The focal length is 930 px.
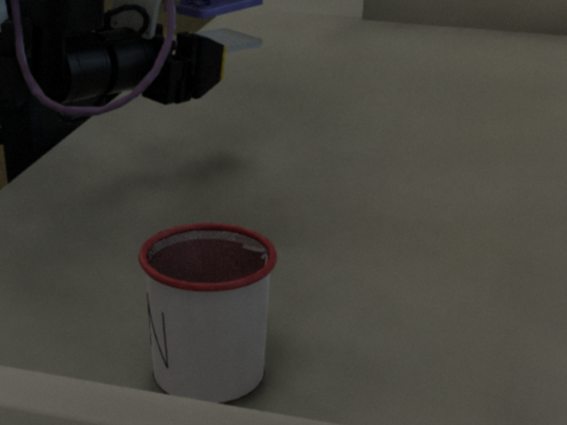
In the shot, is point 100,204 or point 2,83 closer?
point 2,83

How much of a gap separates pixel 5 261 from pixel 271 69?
0.639 meters

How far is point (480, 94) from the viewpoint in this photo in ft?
4.145

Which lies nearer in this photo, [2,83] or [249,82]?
[2,83]

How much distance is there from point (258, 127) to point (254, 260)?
49.4 centimetres

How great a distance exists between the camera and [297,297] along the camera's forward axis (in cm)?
76.0

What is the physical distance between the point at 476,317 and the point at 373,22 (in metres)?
0.953

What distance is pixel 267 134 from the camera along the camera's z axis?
1.104 m

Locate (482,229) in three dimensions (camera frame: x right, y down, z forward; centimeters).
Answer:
(18.8, 1.7, 88.7)

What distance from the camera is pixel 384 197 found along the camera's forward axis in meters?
0.949

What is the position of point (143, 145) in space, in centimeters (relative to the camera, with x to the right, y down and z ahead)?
(-15.9, -7.6, 105.8)

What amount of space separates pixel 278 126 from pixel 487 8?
60.3 cm

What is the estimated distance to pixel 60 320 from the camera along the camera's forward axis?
0.715m

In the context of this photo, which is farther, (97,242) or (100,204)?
(100,204)

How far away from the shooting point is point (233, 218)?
2.928 feet

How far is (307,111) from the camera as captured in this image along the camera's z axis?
118.0 centimetres

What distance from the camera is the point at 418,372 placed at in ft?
2.195

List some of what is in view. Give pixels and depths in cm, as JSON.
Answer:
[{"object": "cup", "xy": [186, 301], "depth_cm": 58.6}]
